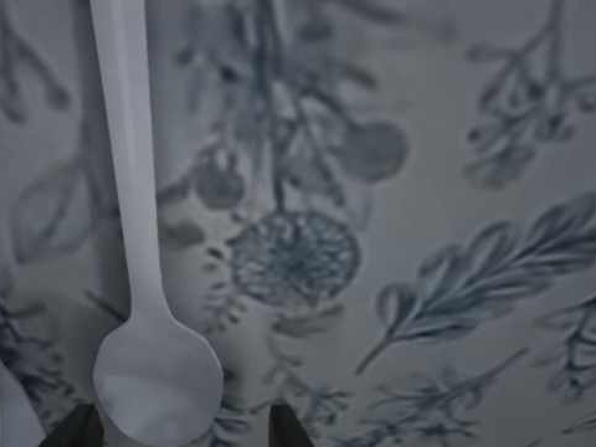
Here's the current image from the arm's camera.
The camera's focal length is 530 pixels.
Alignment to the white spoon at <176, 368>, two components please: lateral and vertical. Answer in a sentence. Shift 0.2 cm to the left and 1.1 cm up.
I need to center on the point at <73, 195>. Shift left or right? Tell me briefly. Left, I think.
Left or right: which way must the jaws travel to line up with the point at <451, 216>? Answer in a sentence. The answer is right.
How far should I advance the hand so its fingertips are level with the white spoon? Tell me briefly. 0.8 cm or so.
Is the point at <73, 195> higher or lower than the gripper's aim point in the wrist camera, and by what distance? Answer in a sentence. It's 6.2 cm up.
